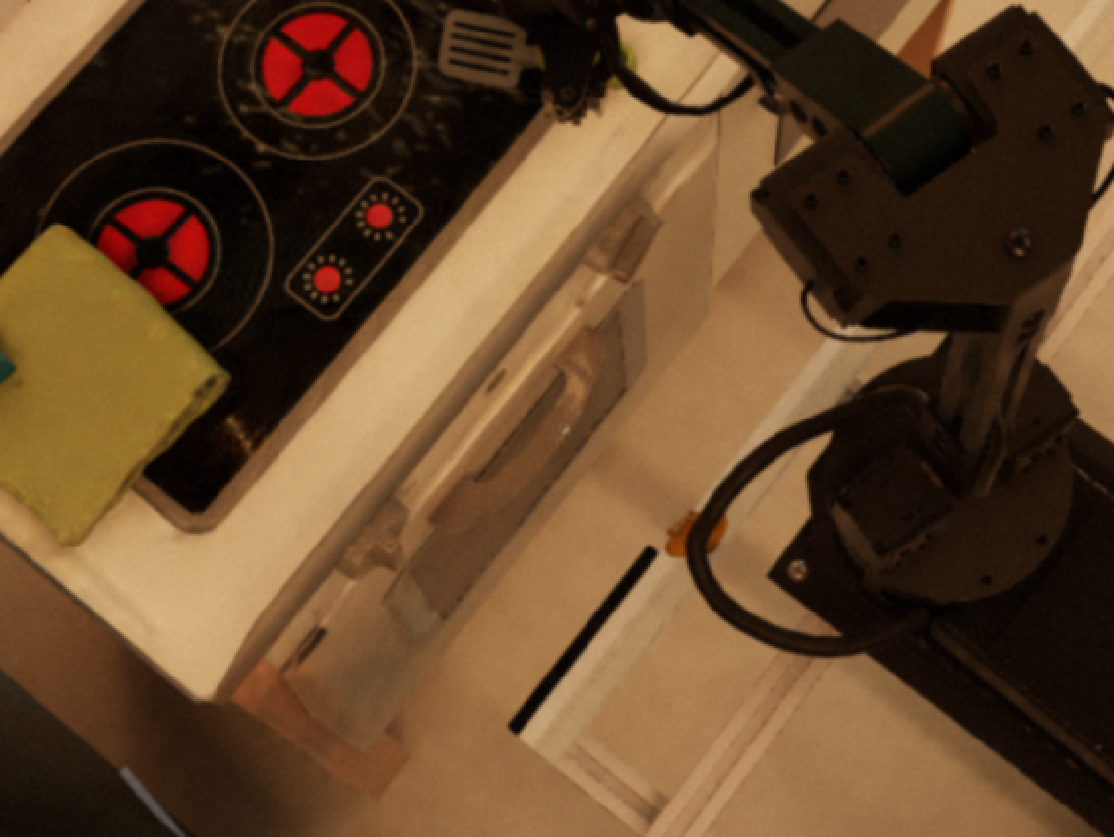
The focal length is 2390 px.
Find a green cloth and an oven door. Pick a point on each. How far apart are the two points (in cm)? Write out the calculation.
Green cloth: pixel (124, 383), depth ≈ 104.3 cm
Oven door: pixel (498, 524), depth ≈ 136.4 cm
Offset across the image ≈ 18.8 cm
Depth offset = 136.4 - 104.3 = 32.1 cm
Straight-line distance = sqrt(offset across the image^2 + depth offset^2) = sqrt(18.8^2 + 32.1^2) = 37.2 cm
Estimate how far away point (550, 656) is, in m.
1.678
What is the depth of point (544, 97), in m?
1.035
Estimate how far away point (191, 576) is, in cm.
102.5
